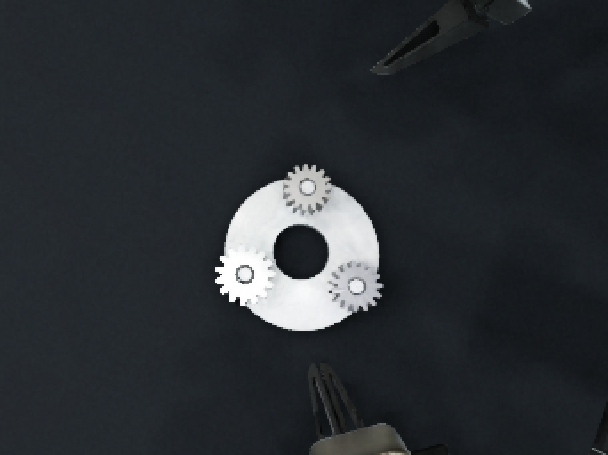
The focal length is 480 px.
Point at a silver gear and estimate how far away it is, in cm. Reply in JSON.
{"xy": [345, 272], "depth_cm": 40.1}
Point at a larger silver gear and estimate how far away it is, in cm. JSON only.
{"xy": [260, 283], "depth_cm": 40.1}
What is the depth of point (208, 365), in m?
0.427
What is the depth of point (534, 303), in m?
0.418
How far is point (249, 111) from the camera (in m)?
0.474
